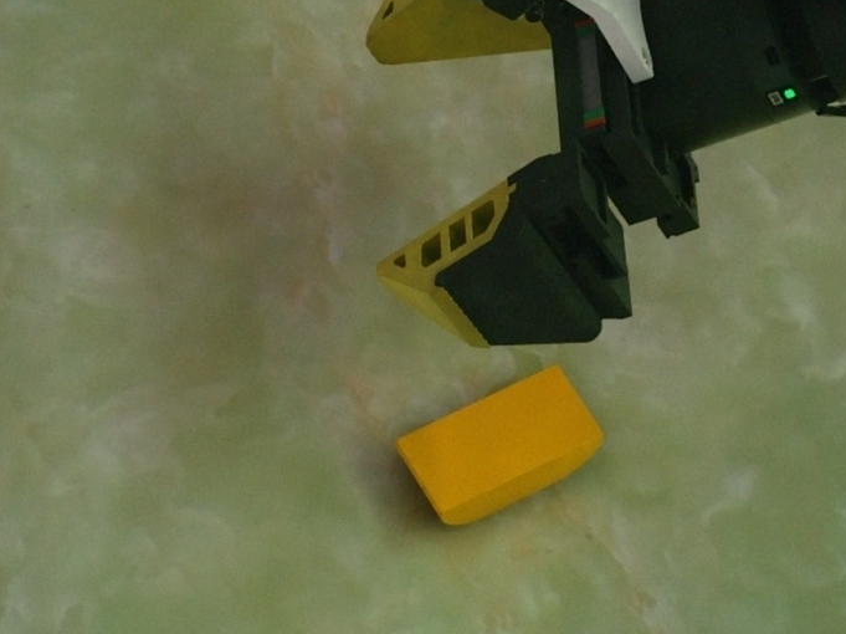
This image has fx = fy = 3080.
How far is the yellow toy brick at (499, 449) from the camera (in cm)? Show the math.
Actual size ~ 6.4 cm
Edge pixels: (421, 487), (586, 409)
Size in the image = sqrt((586 - 421)**2 + (487 - 409)**2) = 183 px
Depth = focal length * actual size / size in the image = 3080 * 6.4 / 183 = 107.7 cm
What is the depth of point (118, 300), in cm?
110.1
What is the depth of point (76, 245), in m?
1.11
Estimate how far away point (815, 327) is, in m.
1.10
